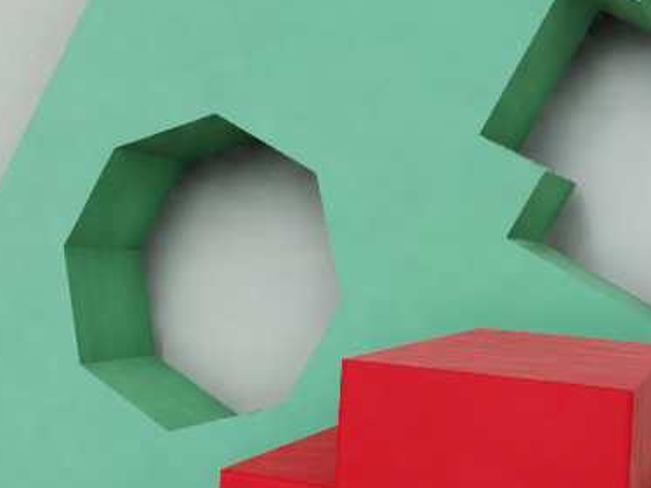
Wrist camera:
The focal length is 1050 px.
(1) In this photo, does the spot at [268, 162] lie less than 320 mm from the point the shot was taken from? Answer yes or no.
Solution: yes
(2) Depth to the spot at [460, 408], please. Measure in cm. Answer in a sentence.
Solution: The z-distance from the camera to the spot at [460, 408] is 7.4 cm.
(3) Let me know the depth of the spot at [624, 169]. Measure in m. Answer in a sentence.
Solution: The estimated depth of the spot at [624, 169] from the camera is 0.148 m.
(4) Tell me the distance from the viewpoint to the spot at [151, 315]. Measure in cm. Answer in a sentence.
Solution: The spot at [151, 315] lies at roughly 17.9 cm from the camera.
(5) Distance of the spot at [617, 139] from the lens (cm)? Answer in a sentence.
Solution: Seen from the camera, the spot at [617, 139] lies at a depth of 14.8 cm.
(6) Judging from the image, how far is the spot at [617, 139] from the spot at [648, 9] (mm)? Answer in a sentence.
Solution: The Euclidean distance from the spot at [617, 139] to the spot at [648, 9] measures 23 mm.
